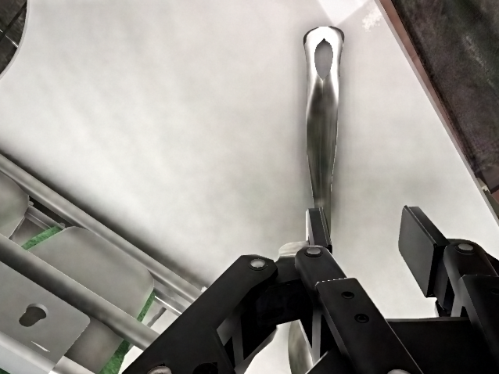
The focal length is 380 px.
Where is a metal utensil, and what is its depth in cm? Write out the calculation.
Location: (324, 122)
Edges: (305, 132), (337, 132)
Size in pixels = 337 − 305 = 32 px
Real size ≈ 1.6 cm
Distance from the camera = focal length × real size ÷ size in pixels = 380 × 1.6 ÷ 32 = 19.0 cm
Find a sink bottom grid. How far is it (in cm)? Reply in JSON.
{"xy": [8, 26], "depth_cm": 36.9}
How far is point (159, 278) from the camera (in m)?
0.229
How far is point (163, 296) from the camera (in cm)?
23.5
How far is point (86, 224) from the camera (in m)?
0.217
